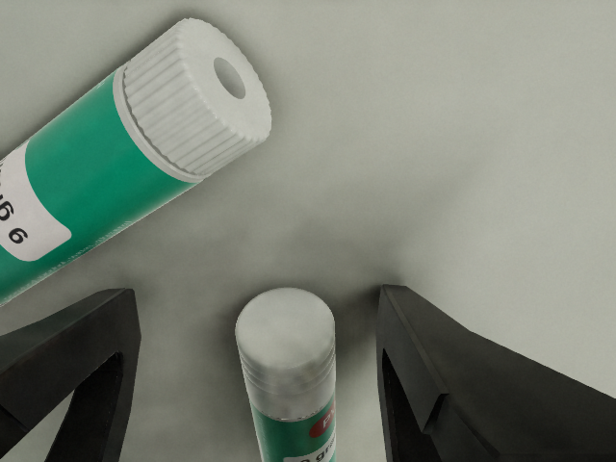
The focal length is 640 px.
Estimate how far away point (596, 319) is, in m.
0.141
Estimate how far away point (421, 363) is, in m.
0.085
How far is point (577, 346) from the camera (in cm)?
14.8
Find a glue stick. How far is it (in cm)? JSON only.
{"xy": [102, 183], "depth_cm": 8.7}
